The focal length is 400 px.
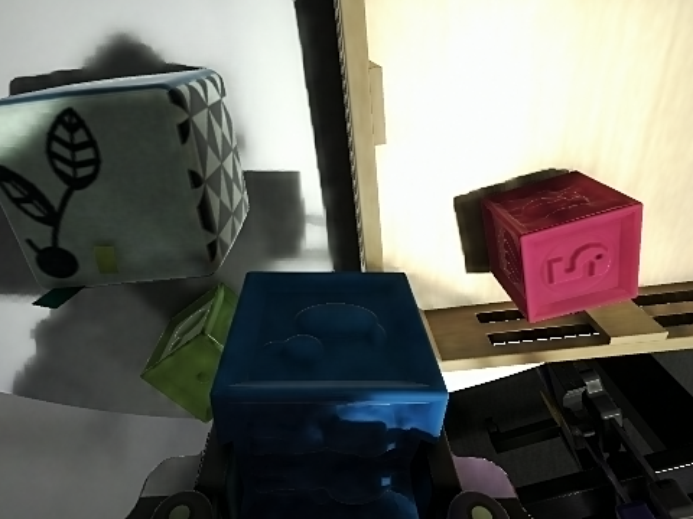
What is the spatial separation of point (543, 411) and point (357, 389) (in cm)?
159.0

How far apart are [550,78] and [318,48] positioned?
117mm

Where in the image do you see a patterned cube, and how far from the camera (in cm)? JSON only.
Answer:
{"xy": [134, 139], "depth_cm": 13.8}

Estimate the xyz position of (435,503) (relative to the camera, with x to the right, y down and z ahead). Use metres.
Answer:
(0.019, 0.054, 0.091)

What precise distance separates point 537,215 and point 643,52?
0.092 m

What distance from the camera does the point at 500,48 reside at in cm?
20.0

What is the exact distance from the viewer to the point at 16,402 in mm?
567

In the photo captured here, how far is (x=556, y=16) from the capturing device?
0.640 feet

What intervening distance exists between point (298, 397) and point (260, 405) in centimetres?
1.3

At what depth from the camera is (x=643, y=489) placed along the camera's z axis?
1.193 ft

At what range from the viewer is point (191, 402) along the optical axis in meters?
0.243

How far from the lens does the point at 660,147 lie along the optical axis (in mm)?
230

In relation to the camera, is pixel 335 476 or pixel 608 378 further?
pixel 608 378

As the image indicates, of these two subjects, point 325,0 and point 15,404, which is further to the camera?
point 15,404

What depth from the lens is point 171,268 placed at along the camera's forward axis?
0.165 meters

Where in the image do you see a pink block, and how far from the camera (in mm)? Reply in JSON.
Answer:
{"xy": [540, 238], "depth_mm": 195}

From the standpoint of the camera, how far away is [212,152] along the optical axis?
0.552ft

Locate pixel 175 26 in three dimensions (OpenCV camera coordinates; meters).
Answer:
(-0.083, -0.113, 0.189)

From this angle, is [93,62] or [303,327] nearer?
[303,327]
